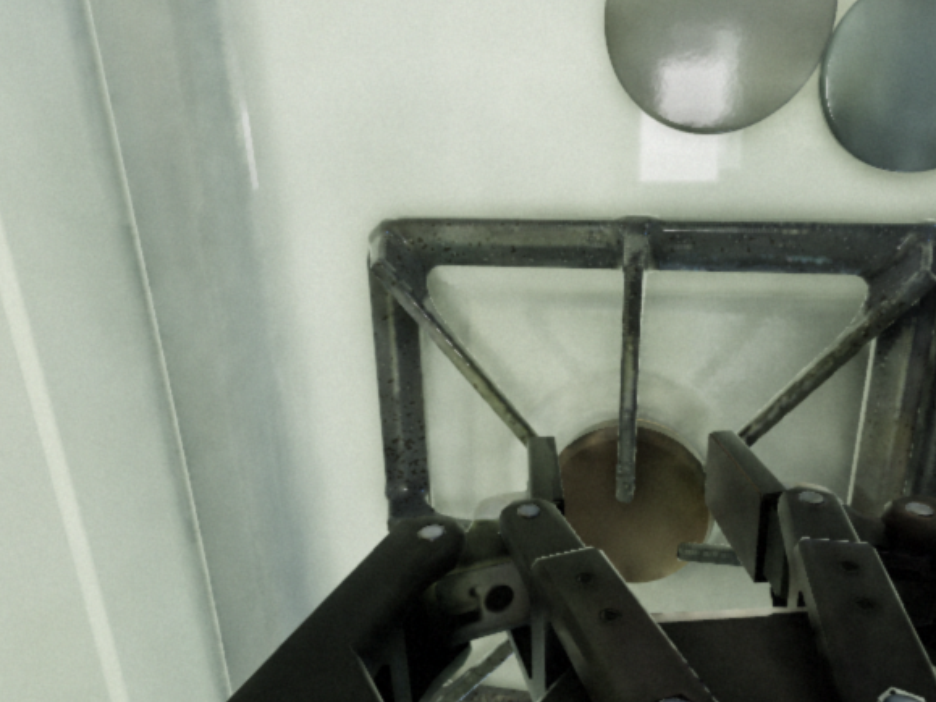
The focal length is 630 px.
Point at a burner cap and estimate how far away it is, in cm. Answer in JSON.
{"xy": [715, 55], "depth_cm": 22.4}
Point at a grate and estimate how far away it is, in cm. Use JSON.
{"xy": [907, 282], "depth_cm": 21.6}
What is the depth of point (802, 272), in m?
0.245
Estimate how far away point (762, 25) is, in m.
0.219
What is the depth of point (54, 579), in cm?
15.3
